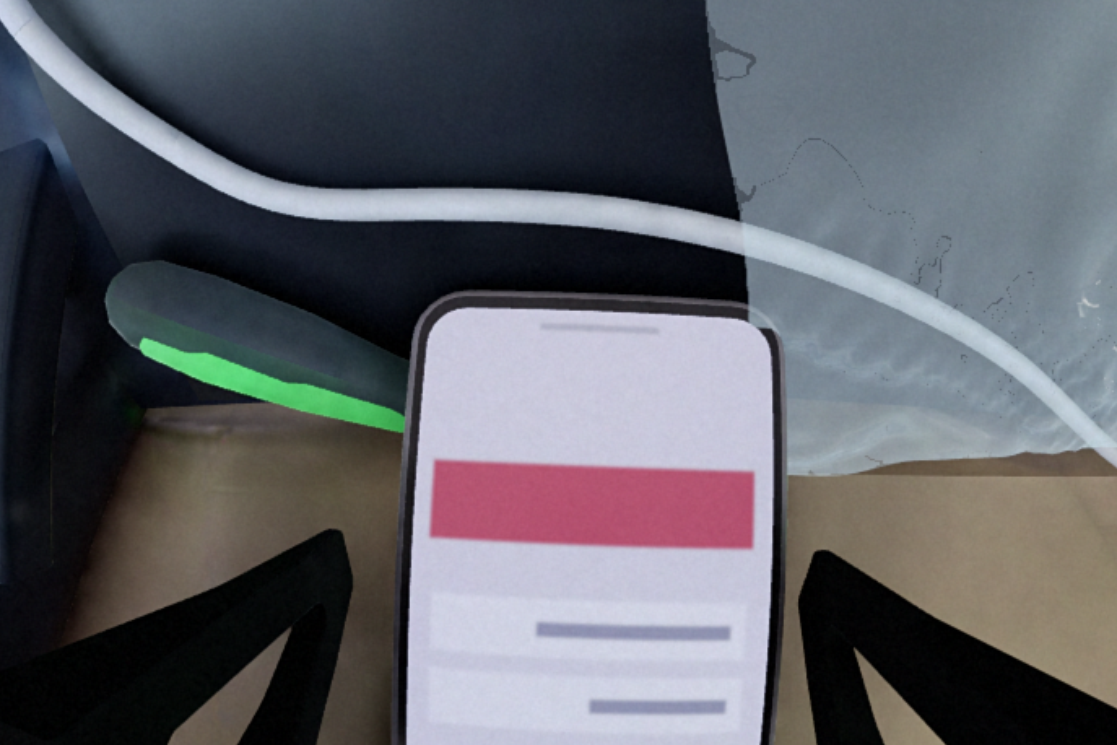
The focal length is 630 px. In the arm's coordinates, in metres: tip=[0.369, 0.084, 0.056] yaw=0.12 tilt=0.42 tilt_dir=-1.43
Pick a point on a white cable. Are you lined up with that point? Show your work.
White cable: pixel (96, 91)
Where the gripper would land: (580, 483)
Gap right in the picture: about -0.088 m
Gap up in the picture: about 0.079 m
Picture right, in the arm's axes = (cos(yaw), sin(yaw)) = (cos(0.12), sin(0.12)) = (0.993, 0.120)
Picture up, in the arm's axes = (-sin(yaw), cos(yaw)) = (-0.120, 0.993)
Move = gap right * picture right + gap up * picture up = -0.088 * (0.993, 0.120) + 0.079 * (-0.120, 0.993) = (-0.097, 0.068) m
Target = tip + move = (0.369, 0.084) + (-0.097, 0.068) = (0.272, 0.152) m
Distance to move = sqrt((-0.097)^2 + 0.068^2) = 0.118 m
Lined up (within 0.02 m)? 0.118 >= 0.02, so no
